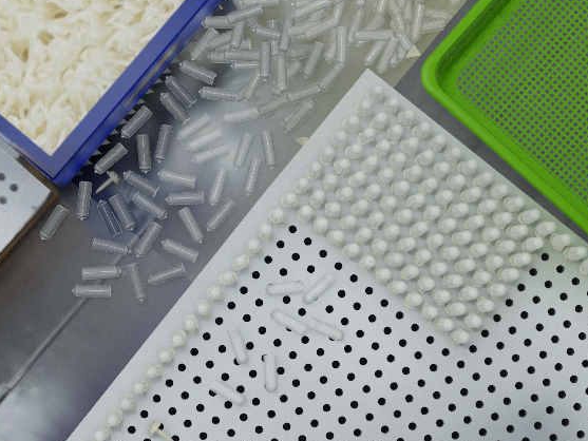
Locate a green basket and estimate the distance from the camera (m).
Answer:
(449, 77), 1.829 m

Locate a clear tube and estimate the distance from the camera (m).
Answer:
(294, 285), 1.739 m

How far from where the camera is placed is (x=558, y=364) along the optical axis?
180.9 centimetres

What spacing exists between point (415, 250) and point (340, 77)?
0.799 ft

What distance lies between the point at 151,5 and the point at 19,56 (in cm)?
17.1

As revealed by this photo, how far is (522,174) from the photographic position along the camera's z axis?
69.01 inches

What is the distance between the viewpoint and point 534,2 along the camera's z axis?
184.0 centimetres

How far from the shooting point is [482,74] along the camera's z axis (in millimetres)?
1831

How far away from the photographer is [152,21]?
67.60 inches

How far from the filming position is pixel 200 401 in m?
1.739

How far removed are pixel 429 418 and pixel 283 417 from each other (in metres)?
0.181

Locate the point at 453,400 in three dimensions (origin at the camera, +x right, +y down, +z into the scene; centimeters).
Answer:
(19.8, 22.4, 175.2)

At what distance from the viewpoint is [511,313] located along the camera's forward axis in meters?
1.762

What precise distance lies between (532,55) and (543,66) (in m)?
0.020

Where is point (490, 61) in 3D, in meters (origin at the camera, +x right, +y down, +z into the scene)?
(0.255, -0.206, 1.832)

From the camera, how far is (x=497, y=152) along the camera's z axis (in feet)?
5.752

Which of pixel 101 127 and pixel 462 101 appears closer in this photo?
pixel 101 127
